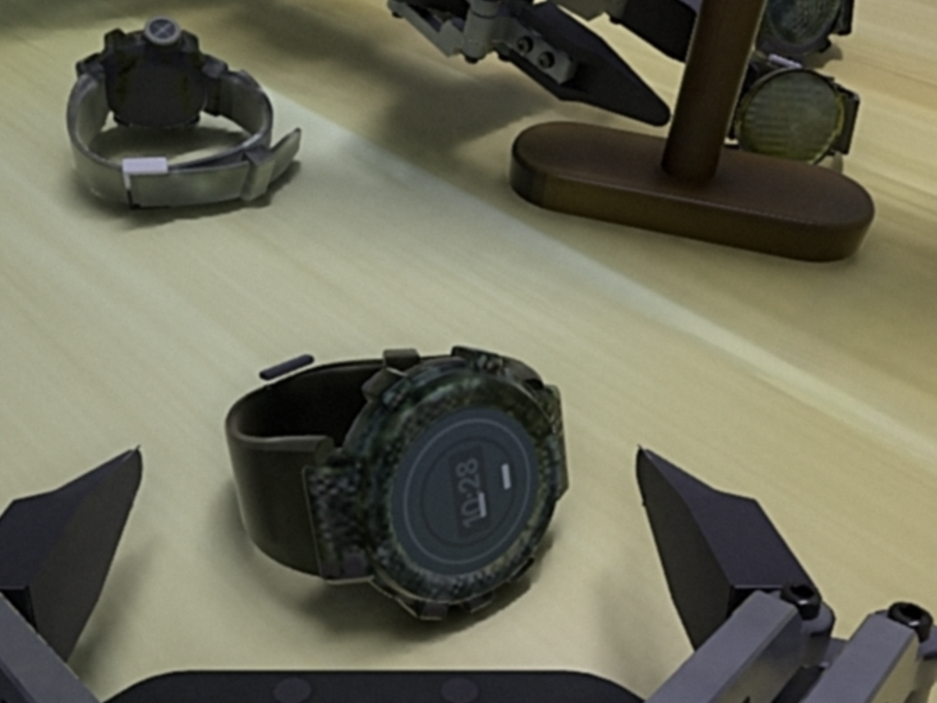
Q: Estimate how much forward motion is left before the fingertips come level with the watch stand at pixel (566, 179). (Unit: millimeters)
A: Approximately 131 millimetres.
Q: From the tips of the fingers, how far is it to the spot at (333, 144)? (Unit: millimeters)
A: Approximately 184 millimetres.
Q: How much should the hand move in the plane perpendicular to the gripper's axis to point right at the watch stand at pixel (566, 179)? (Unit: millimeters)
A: Right by 60 millimetres and up by 30 millimetres.
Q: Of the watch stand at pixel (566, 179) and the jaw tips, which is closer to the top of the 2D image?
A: The watch stand at pixel (566, 179).
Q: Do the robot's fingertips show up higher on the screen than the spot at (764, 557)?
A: Yes.
